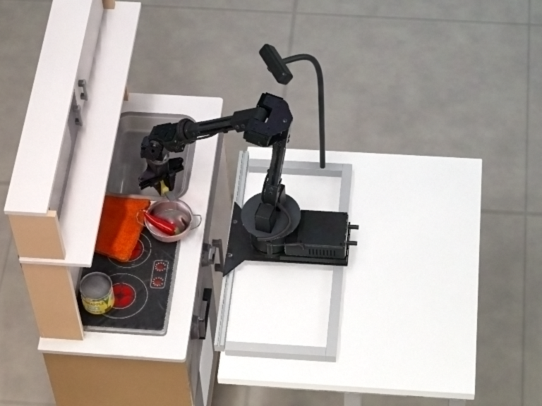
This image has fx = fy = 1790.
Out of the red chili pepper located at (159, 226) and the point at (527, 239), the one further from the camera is the point at (527, 239).
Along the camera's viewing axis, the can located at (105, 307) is 3.49 m out.
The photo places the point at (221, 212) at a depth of 3.93 m.
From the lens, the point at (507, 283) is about 4.15 m away.
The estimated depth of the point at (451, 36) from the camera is 4.61 m.
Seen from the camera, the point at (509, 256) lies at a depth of 4.19 m.
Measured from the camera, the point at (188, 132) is 3.39 m away.
